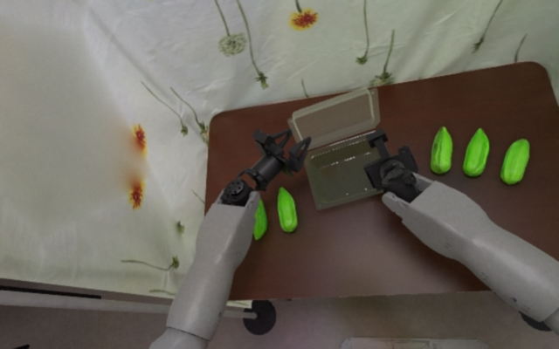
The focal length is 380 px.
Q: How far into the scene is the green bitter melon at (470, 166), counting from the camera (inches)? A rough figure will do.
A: 38
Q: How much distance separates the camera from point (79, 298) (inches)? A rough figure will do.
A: 29
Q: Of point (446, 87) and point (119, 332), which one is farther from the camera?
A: point (119, 332)
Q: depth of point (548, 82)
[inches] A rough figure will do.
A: 40
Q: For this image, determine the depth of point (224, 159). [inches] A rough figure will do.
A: 48
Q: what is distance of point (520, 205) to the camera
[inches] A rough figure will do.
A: 37
